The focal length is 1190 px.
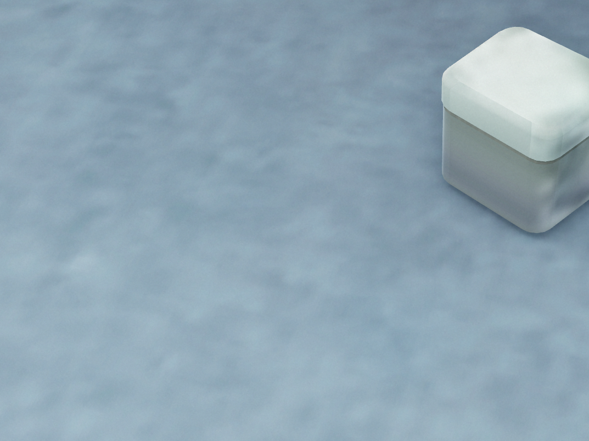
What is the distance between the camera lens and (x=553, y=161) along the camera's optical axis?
244 millimetres

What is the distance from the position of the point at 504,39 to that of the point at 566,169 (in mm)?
32

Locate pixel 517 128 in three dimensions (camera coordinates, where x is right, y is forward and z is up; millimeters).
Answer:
(45, 241, 19)

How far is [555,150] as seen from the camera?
0.241m

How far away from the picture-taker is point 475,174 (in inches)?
10.32

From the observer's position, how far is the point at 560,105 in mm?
242

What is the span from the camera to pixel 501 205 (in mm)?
262

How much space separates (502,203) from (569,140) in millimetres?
25

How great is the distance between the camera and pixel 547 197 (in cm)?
25.2

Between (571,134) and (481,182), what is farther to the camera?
(481,182)

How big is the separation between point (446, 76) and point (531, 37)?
0.070ft

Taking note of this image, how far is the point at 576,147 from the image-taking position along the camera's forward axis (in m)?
0.246

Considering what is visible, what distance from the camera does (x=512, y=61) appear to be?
0.825 feet

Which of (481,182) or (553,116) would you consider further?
(481,182)

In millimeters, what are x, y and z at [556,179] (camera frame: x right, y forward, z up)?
(55, 249, 9)

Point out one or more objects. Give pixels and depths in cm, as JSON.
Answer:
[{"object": "small rounded box", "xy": [520, 150], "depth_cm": 24.5}]
